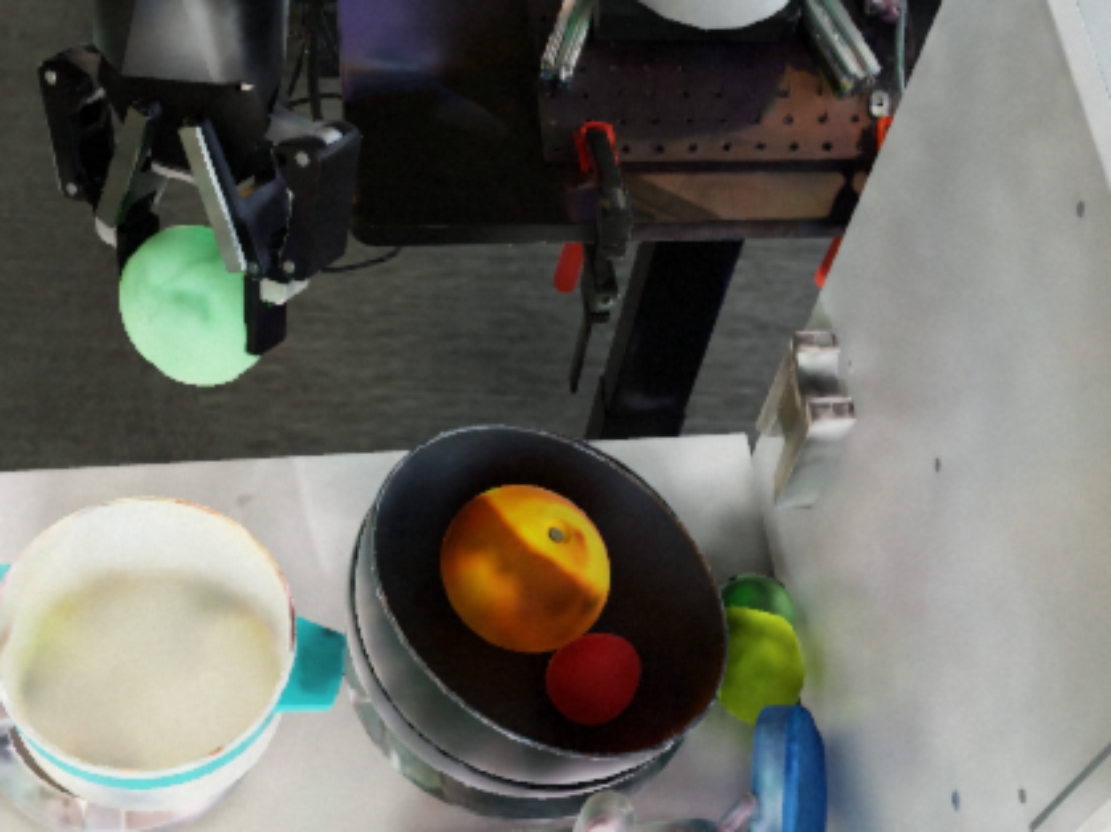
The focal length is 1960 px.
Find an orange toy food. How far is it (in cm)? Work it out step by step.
Location: (499, 578)
Edges: (440, 568), (609, 568)
Size in pixels = 609 - 440 = 169 px
Actual size: about 7.5 cm
Depth = focal length * actual size / size in pixels = 1960 * 7.5 / 169 = 87.0 cm
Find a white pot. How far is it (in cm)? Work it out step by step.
Location: (112, 610)
Edges: (56, 522), (245, 770)
Size in pixels = sqrt((245 - 56)^2 + (770 - 522)^2) = 312 px
Actual size: about 13.2 cm
Depth = focal length * actual size / size in pixels = 1960 * 13.2 / 312 = 82.9 cm
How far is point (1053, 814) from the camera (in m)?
0.629
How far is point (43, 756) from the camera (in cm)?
79.4
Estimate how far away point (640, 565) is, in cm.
90.5
